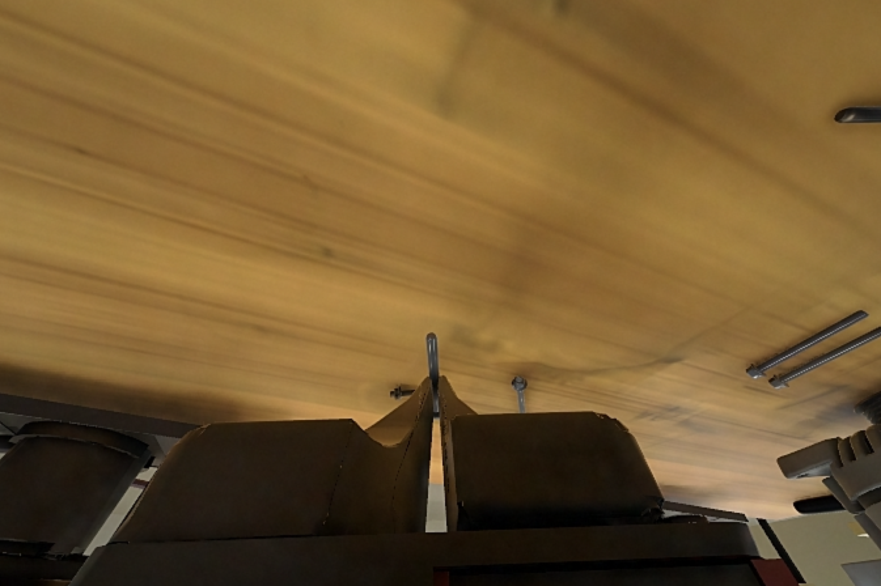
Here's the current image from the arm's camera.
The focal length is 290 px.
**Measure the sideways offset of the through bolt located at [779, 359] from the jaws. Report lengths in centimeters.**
Right: 21.5 cm

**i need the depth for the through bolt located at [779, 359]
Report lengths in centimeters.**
18.5 cm

